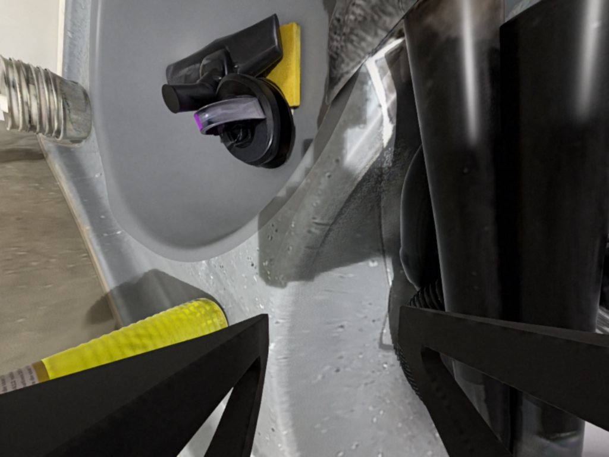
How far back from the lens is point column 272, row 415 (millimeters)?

~193 millimeters

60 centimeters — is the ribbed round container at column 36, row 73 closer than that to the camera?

yes

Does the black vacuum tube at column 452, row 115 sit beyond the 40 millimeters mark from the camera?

yes

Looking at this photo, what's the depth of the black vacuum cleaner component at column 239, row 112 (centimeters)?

~30.0 centimeters

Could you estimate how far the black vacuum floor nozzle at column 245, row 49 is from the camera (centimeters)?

~34.8 centimeters

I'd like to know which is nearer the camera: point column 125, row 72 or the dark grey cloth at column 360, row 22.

the dark grey cloth at column 360, row 22

